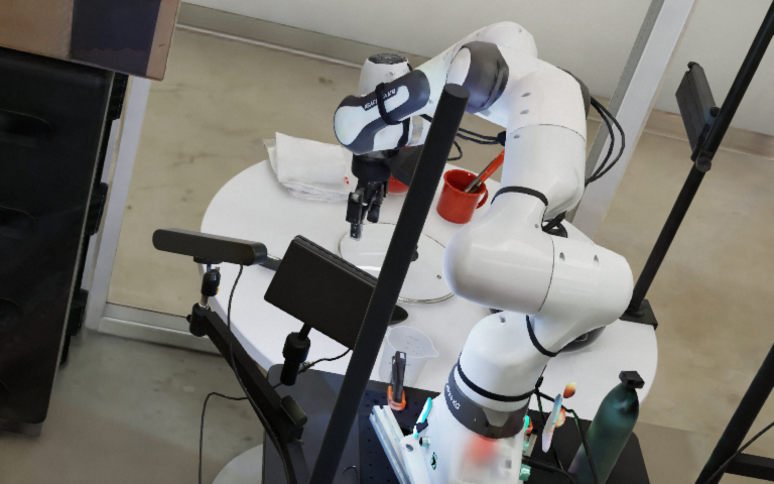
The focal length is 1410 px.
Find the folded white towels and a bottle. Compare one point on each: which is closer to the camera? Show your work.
Folded white towels: at (321, 161), depth ≈ 286.3 cm
Bottle: at (615, 405), depth ≈ 204.0 cm
Compare the depths: 204.0 < 286.3
Answer: bottle
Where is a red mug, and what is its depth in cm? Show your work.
Location: (453, 203)
Opposite edges: (456, 223), (469, 172)
Size in the image = √((469 − 456)² + (223 − 172)²) = 53 px
Real size ≈ 11.3 cm
Distance = focal length × real size / size in the image = 1410 × 11.3 / 53 = 300.6 cm
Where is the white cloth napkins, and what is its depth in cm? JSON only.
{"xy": [314, 192], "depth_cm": 282.4}
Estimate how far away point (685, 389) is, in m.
3.93
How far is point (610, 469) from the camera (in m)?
2.10
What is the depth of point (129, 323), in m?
3.44
